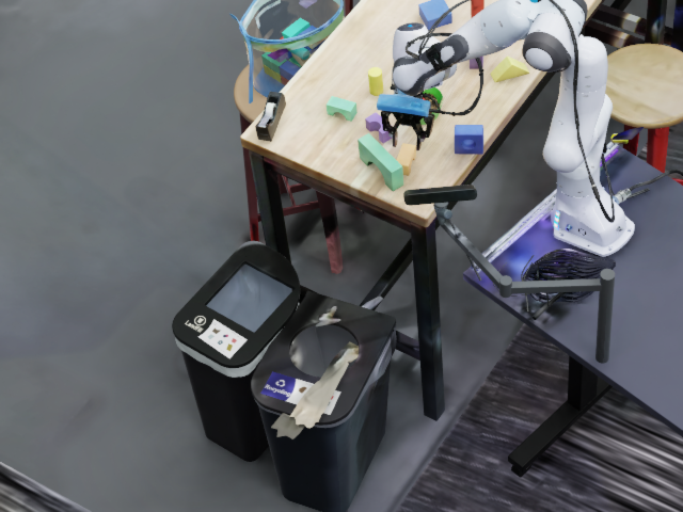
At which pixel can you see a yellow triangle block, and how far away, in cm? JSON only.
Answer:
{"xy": [515, 68], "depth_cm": 466.8}

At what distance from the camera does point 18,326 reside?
5535 millimetres

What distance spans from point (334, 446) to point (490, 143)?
94.2 cm

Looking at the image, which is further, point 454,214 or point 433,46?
point 454,214

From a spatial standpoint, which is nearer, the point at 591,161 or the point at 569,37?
the point at 569,37

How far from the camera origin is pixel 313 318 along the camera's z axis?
189.44 inches

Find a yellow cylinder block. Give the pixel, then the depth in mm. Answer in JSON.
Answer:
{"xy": [372, 77], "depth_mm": 4636}

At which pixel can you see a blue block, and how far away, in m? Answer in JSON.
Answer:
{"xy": [464, 143], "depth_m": 4.523}

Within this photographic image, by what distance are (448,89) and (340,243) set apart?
3.594 ft

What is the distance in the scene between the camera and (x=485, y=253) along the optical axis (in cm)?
441.7

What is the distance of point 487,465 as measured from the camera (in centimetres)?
506.4

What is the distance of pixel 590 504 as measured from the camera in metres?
4.96

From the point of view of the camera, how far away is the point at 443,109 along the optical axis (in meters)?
4.64

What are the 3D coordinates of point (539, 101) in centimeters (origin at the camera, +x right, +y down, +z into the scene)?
(70.0, -54.5, 599.3)

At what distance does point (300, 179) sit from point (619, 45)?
1.59 metres

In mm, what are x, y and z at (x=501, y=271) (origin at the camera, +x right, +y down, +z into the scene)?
(415, 40, 4411)

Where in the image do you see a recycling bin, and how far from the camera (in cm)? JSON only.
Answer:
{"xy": [334, 431], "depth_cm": 464.8}

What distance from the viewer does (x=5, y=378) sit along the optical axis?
17.741 feet

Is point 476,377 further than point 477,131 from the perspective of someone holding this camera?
Yes

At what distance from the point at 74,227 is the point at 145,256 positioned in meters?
0.29

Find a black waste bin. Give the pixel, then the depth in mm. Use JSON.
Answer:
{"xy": [206, 337], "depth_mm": 4790}

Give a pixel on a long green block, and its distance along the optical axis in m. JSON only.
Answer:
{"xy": [392, 178], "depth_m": 4.427}

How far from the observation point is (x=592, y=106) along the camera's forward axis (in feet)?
13.41
